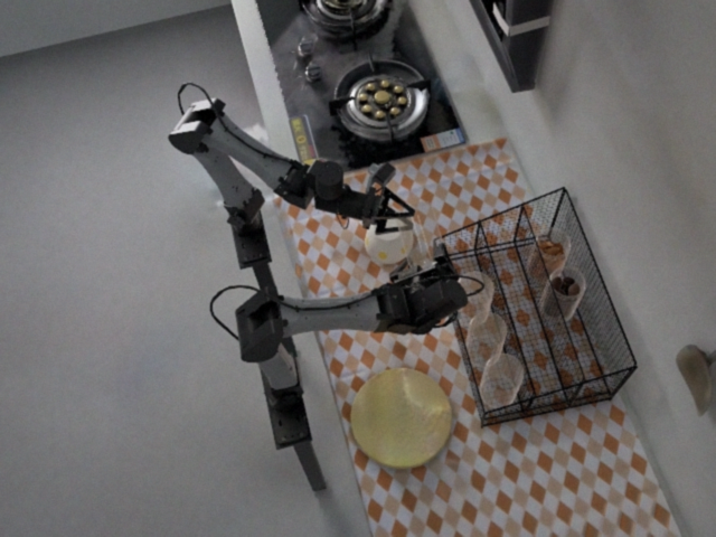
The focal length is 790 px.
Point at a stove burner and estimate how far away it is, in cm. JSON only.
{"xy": [382, 64], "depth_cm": 215.5}
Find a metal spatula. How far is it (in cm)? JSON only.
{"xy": [691, 358], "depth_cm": 134.9}
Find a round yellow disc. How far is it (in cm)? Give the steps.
Location: (411, 403)
Edge pixels: (351, 418), (451, 418)
Size in the image = 451 - 351 = 100 px
Actual size ≈ 21.6 cm
Distance from the camera = focal length · actual size / size in the image = 790 · 21.6 / 100 = 170.6 cm
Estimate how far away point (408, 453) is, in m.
1.67
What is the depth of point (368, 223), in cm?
162.4
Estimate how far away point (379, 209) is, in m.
1.58
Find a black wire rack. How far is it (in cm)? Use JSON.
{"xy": [523, 411], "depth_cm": 170.2}
